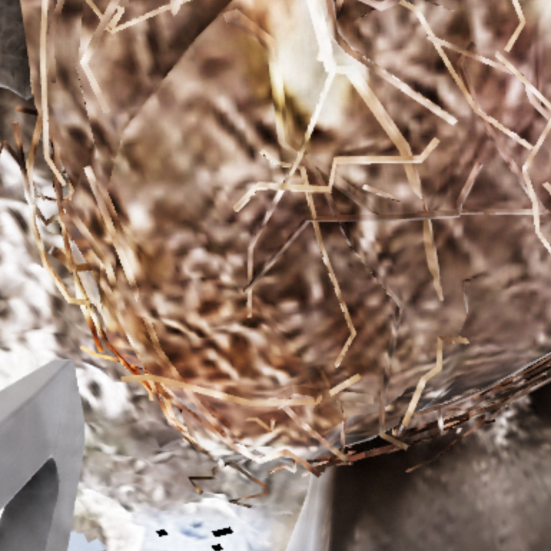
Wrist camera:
### From the camera, how far is the surface at 530,431?
~0.19 metres

### Of the two, the surface at 93,231 and the surface at 215,62, which one is farther back?
the surface at 93,231

### Does the camera see the surface at 321,49 from a shorter distance than the surface at 503,488? Return a boolean.
true

### What's the distance to the surface at 191,77 from the camera position?
~0.15 metres

### Range to the surface at 397,229?
~0.15 metres

